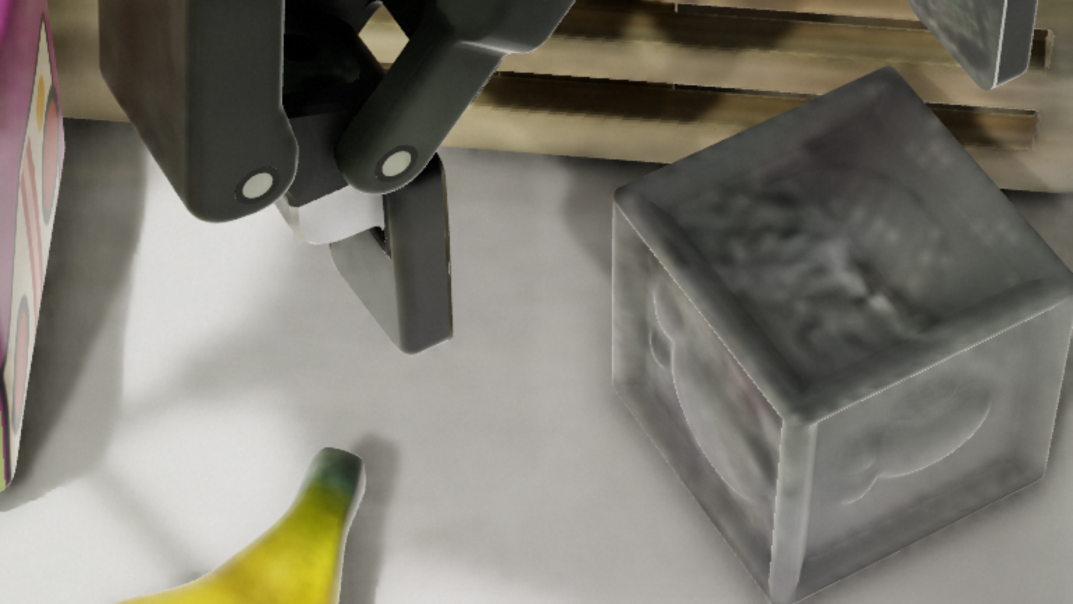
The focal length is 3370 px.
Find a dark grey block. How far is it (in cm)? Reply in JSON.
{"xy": [926, 389], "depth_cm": 52.9}
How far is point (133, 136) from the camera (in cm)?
61.7
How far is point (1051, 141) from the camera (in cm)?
59.3
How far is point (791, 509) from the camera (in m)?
0.528
